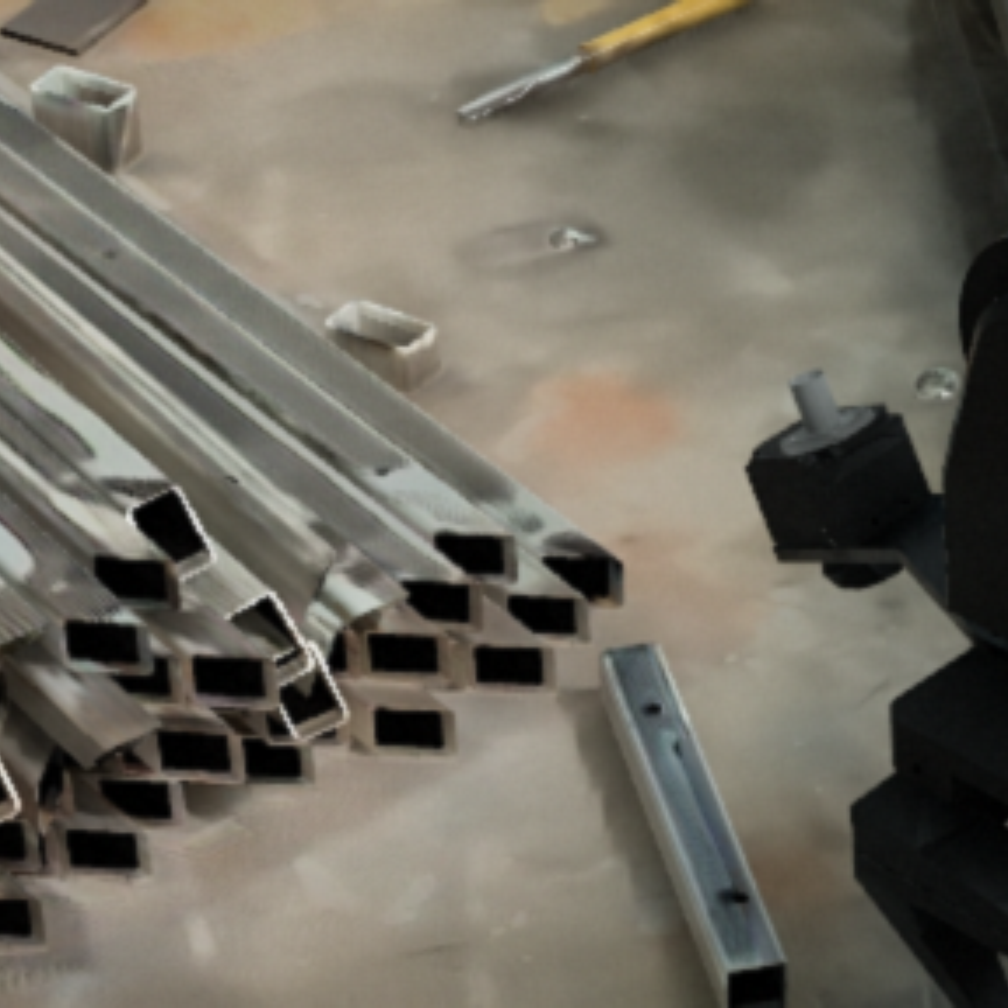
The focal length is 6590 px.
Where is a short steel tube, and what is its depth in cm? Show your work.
Position in the image: (715, 883)
Edge pixels: (658, 843), (727, 816)
Apparent size = sqrt((727 - 658)^2 + (843 - 816)^2) = 74 px
Physical size: about 1.7 cm
Distance = focal length * physical size / apparent size = 6590 * 1.7 / 74 = 151.4 cm
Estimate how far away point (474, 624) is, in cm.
160.2
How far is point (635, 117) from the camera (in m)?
1.821
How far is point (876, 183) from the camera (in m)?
1.780
